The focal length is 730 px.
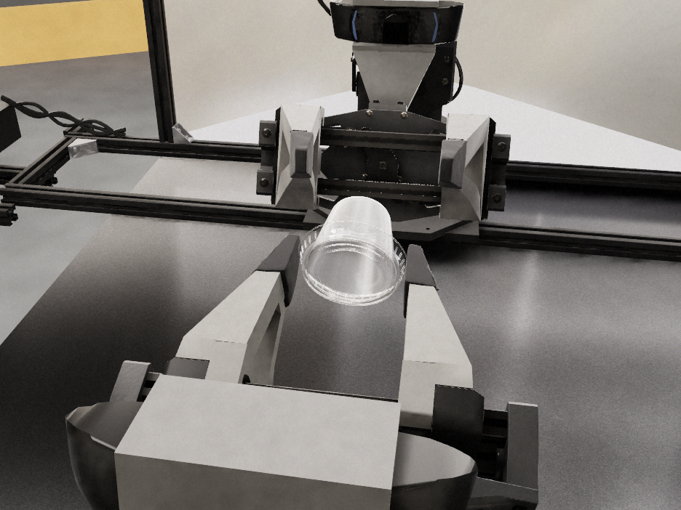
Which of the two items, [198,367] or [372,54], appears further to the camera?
[372,54]

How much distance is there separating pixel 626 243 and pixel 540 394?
254 mm

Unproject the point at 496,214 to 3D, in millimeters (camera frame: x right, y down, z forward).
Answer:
(183, -47, 861)

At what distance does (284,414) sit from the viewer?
0.158 m

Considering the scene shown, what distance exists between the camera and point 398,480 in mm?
146

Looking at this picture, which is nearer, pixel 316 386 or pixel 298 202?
pixel 298 202

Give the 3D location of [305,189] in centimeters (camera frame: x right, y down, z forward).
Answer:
(-2.0, -3.8, 42.3)

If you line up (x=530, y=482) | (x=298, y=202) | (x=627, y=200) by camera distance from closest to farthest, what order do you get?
(x=530, y=482) < (x=298, y=202) < (x=627, y=200)

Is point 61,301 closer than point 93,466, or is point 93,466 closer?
point 93,466

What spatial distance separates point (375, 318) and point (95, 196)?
37.6 cm

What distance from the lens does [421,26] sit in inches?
19.03

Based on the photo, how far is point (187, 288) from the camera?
723 mm

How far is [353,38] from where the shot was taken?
49.5 centimetres

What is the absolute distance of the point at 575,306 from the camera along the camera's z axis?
703 mm

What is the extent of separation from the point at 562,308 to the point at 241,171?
0.456 metres

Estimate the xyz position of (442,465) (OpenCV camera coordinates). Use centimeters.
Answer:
(2.1, 4.3, 15.0)

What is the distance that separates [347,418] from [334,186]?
30.2cm

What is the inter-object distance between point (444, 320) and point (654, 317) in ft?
1.605

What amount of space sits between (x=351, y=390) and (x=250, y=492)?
0.459 metres

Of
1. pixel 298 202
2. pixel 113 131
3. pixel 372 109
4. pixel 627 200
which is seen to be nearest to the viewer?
pixel 298 202

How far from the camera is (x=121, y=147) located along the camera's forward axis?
997mm

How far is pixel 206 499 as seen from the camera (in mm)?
147

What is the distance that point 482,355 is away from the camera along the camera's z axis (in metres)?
0.638
